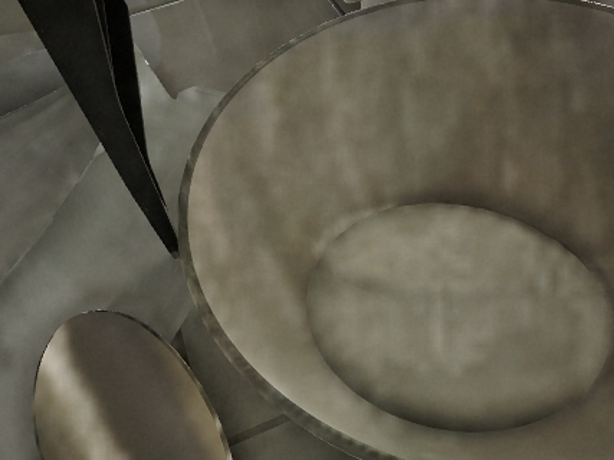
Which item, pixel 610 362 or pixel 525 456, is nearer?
pixel 525 456

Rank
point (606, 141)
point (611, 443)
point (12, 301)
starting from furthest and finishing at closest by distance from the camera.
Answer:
point (12, 301)
point (606, 141)
point (611, 443)

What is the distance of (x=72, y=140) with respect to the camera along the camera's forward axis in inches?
7.34

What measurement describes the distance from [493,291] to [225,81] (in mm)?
150

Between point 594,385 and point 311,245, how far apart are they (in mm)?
77

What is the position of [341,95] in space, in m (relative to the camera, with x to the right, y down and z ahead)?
(0.010, -0.039, 0.155)

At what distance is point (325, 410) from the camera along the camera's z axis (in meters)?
0.101

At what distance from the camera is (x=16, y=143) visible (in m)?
0.198

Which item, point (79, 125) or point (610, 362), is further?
point (79, 125)

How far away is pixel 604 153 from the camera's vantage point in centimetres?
14.4

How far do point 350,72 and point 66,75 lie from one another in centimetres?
7.6

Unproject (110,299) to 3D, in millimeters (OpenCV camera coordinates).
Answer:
(-61, 22, 171)

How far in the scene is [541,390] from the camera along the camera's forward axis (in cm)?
11.6

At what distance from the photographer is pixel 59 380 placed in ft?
0.460

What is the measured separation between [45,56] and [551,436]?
8.53 inches

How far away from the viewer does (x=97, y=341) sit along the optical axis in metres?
0.144

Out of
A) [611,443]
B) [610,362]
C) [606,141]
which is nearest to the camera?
[611,443]

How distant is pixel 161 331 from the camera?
161 millimetres

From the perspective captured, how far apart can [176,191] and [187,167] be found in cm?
8.1

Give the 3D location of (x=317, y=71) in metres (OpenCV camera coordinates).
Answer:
(0.003, -0.044, 0.148)

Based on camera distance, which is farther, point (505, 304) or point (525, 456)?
point (505, 304)

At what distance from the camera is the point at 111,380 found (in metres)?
0.142

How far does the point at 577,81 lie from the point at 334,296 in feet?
0.290
